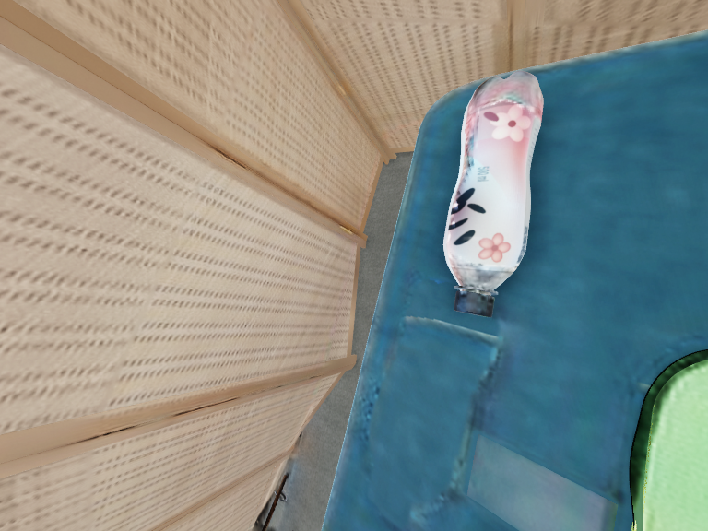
> How far away does pixel <503, 487> sit from the point where this was shot? Reply in plain English.
The camera is separated from pixel <503, 487> by 19.2 cm.
> Camera distance of pixel <40, 471>? Reply in plain English.
The photo places pixel <40, 471> at a depth of 35.5 cm.
> how far between pixel <74, 511> and pixel <503, 487>
Reply in plain English.
The real-world distance between pixel <74, 511> and pixel <503, 487> is approximately 72.7 cm.
